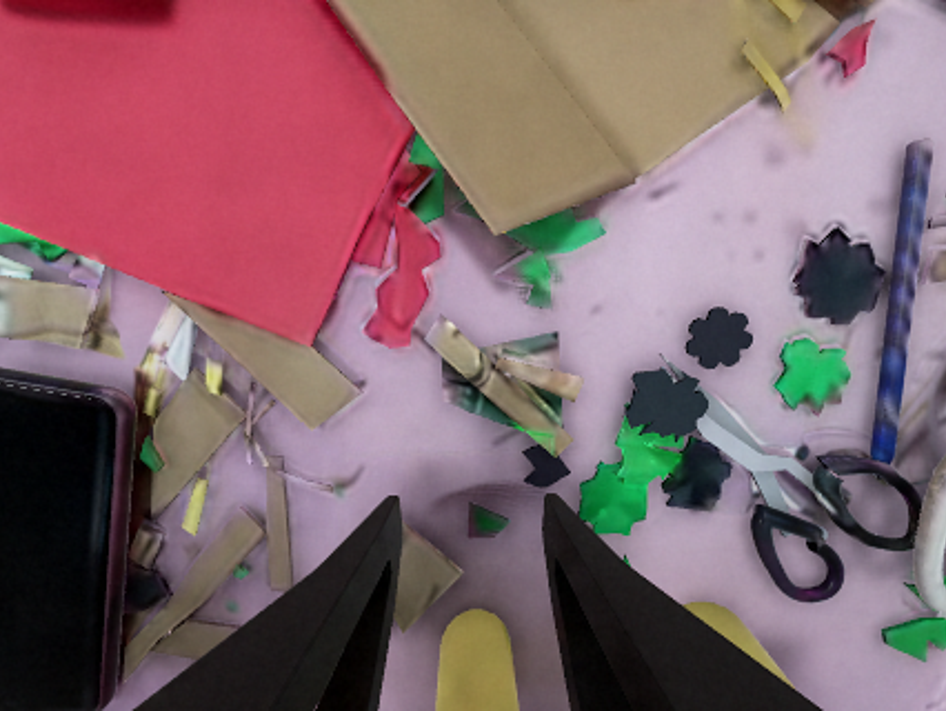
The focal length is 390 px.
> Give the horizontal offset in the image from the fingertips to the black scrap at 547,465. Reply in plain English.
About 36 mm right.
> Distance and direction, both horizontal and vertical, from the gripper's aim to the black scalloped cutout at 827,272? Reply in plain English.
It needs 157 mm right and 45 mm up.
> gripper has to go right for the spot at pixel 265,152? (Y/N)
N
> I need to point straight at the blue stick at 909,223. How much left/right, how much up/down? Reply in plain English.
Just 186 mm right and 65 mm up.
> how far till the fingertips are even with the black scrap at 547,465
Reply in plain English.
Around 71 mm forward.
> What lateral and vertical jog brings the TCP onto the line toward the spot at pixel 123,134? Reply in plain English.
Go 142 mm left and 99 mm up.
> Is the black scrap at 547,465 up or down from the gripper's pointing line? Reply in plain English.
Move down.
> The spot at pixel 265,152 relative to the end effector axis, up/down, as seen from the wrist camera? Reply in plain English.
About 93 mm up.
